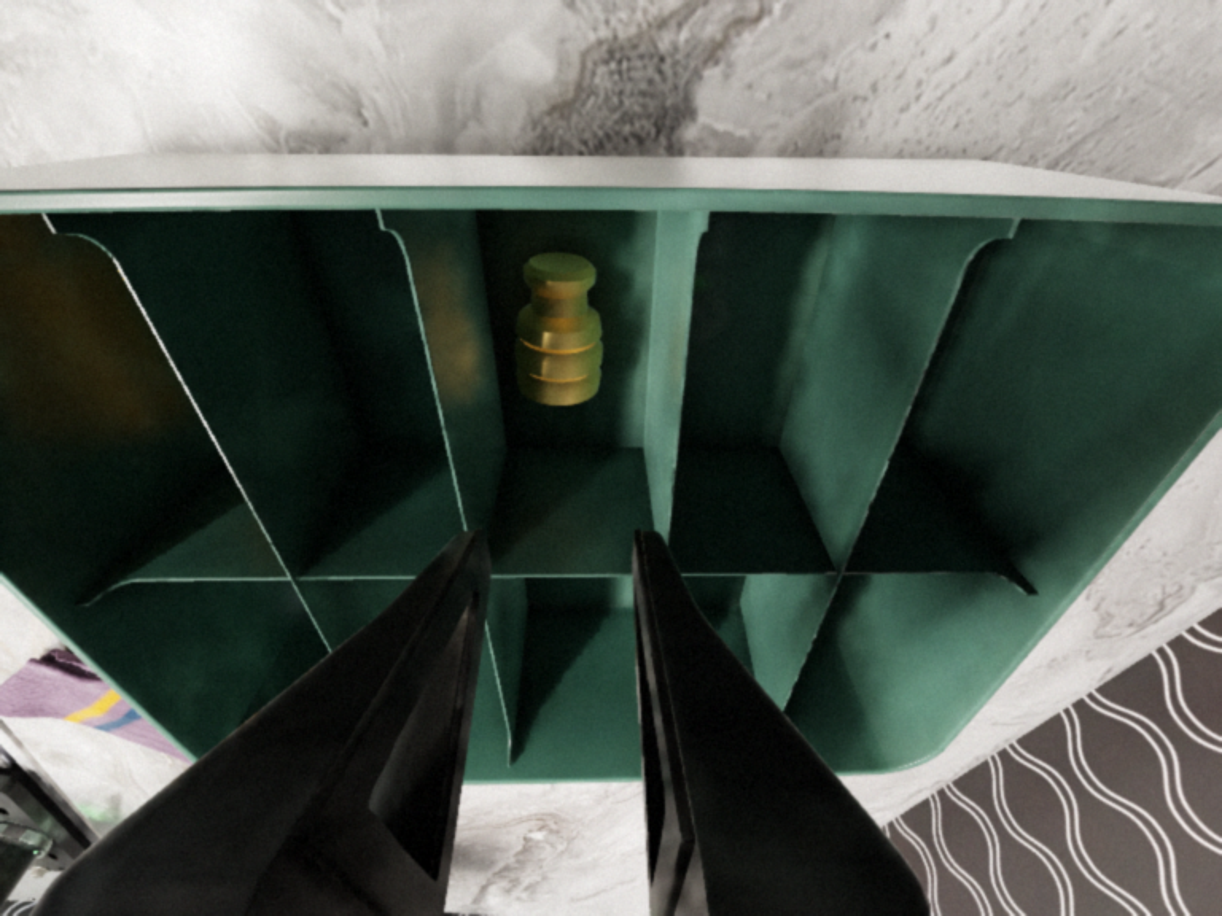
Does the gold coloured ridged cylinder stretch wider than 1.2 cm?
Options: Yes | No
Yes
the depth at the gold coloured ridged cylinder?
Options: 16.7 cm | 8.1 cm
16.7 cm
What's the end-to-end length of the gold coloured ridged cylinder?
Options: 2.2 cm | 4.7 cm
4.7 cm
